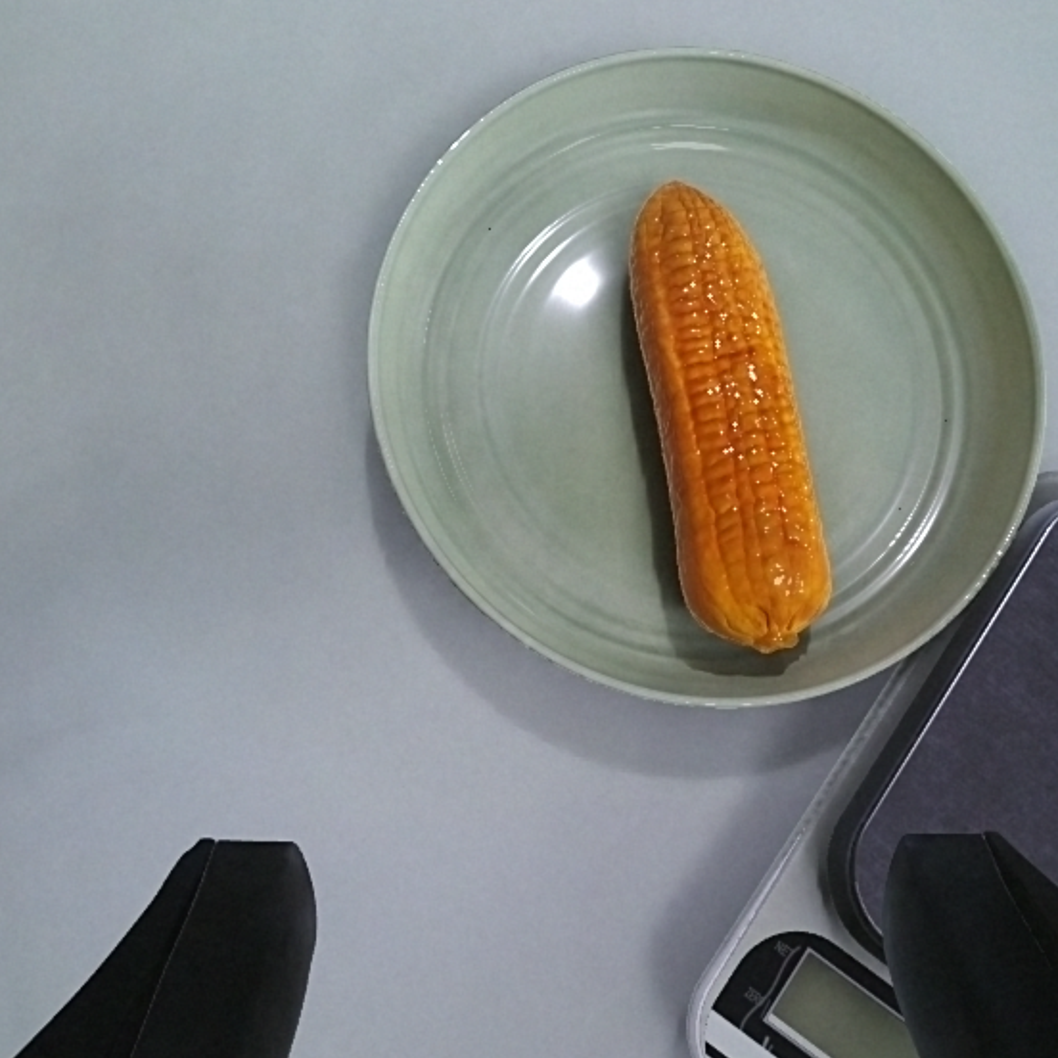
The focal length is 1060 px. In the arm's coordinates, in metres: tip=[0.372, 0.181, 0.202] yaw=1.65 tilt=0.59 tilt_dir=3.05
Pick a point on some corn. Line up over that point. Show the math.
Corn: pixel (752, 520)
Spot straight below the gripper: (518, 804)
Error right in the picture ≈ 0.057 m
Error up in the picture ≈ 0.073 m
Picture right, in the arm's axes = (cos(yaw), sin(yaw)) = (cos(1.65), sin(1.65)) = (-0.079, 0.997)
Picture up, in the arm's axes = (-sin(yaw), cos(yaw)) = (-0.997, -0.079)
Move = error right × picture right + error up × picture up = 0.057 × (-0.079, 0.997) + 0.073 × (-0.997, -0.079) = (-0.077, 0.051) m
Target = tip + move = (0.372, 0.181) + (-0.077, 0.051) = (0.295, 0.232) m
Length of the move = √((-0.077)² + 0.051²) = 0.092 m
Lined up already (within 0.02 m)? 0.092 ≥ 0.02, so no
